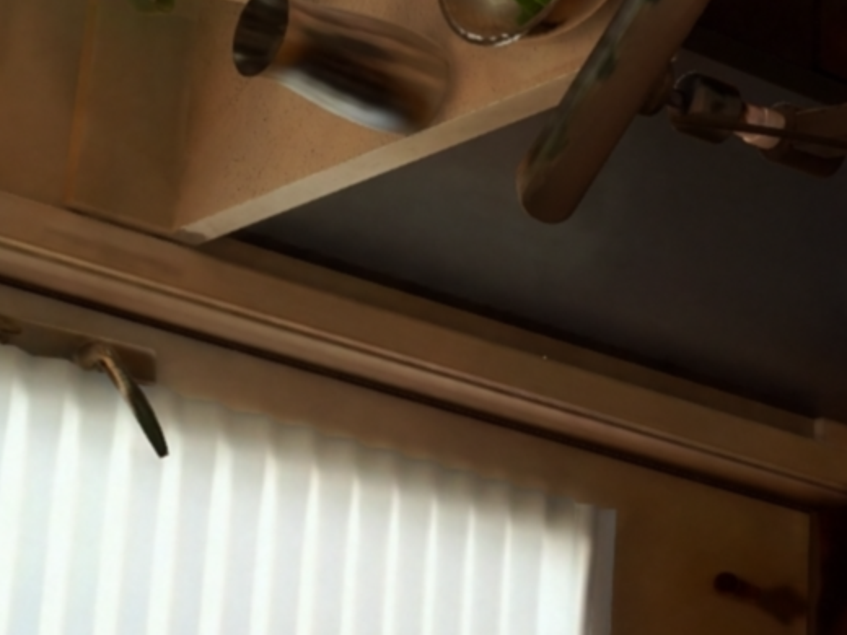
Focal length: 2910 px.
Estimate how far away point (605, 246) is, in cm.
261.9
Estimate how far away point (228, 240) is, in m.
2.657
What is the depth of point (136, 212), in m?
2.576
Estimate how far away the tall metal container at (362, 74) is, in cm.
230.2
